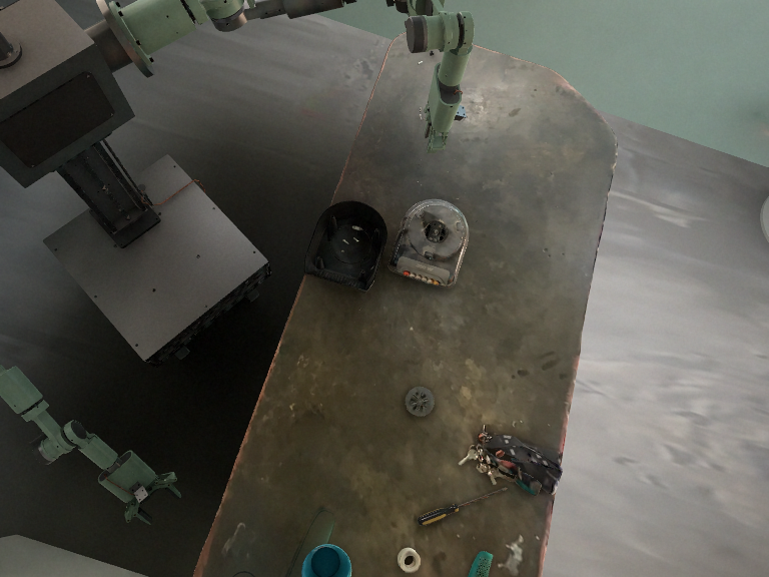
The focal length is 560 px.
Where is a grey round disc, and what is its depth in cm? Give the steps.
Pixel: (423, 404)
Edge pixels: (404, 401), (434, 401)
Size in pixels = 434 - 404 = 30 px
Real size ≈ 5.9 cm
Depth = focal length · real size / size in pixels = 560 · 5.9 / 30 = 110.1 cm
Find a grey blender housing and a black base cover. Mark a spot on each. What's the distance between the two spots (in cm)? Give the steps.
Grey blender housing: pixel (432, 230), depth ≈ 115.0 cm
Black base cover: pixel (345, 258), depth ≈ 119.7 cm
Difference across the image ≈ 18.8 cm
Depth difference = 119.7 - 115.0 = 4.7 cm
Straight-line distance = √(difference across the image² + depth difference²) = √(18.8² + 4.7²) = 19.4 cm
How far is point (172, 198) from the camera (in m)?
2.041
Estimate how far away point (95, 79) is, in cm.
107.8
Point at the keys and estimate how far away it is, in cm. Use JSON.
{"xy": [532, 464], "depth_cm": 109.5}
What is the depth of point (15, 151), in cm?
106.7
